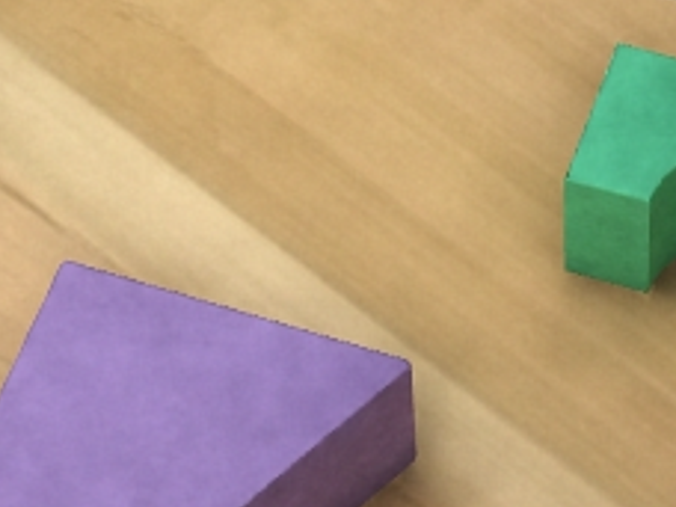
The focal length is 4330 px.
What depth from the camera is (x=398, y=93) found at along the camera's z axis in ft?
3.078

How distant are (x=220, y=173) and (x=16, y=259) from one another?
0.048 metres

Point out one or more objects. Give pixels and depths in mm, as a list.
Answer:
- purple triangle block (191, 437): 850 mm

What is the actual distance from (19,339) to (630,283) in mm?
129

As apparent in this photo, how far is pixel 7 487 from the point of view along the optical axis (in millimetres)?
846

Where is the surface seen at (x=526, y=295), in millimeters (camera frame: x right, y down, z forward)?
(40, 9, 909)

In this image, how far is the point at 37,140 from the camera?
3.070 ft

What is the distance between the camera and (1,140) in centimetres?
93.6

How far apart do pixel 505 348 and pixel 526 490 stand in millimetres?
34

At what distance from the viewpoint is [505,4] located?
0.949 m

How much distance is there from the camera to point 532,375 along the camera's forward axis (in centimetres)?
89.9

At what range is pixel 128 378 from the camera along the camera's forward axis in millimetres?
858

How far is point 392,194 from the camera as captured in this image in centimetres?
92.4

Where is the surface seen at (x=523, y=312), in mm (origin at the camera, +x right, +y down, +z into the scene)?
(39, 12, 907)
